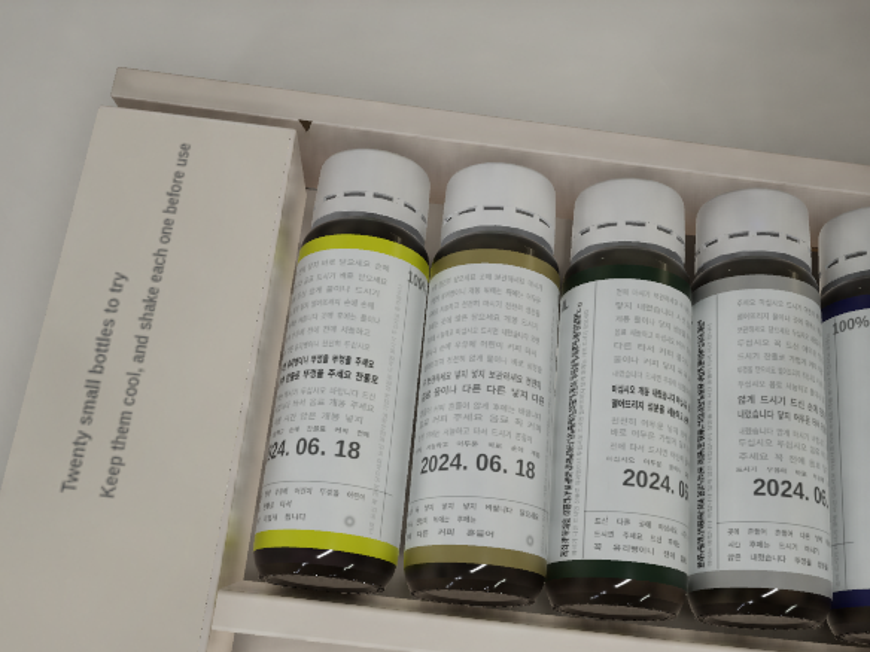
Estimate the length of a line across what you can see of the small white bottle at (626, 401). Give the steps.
Physical size ~ 6.5 cm
Opposite edges: (614, 620), (635, 245)
Size in the image = sqrt((635 - 614)**2 + (620 - 245)**2) = 376 px
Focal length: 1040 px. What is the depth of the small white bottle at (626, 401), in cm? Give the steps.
Distance from the camera = focal length * physical size / size in the image = 1040 * 6.5 / 376 = 18.0 cm
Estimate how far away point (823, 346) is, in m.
0.191
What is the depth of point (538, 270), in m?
0.184
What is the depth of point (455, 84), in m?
0.225
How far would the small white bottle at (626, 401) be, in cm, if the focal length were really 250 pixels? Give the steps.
Distance from the camera = focal length * physical size / size in the image = 250 * 6.5 / 376 = 4.3 cm
